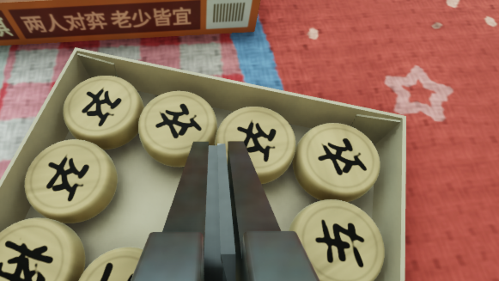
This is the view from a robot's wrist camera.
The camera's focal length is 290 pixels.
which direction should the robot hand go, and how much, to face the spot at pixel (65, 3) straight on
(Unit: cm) Just 6.1 cm to the left and 4.2 cm up.
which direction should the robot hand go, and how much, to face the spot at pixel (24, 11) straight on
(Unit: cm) Just 7.9 cm to the left and 3.9 cm up.
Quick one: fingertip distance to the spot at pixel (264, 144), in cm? Around 2.7 cm, I'd say.
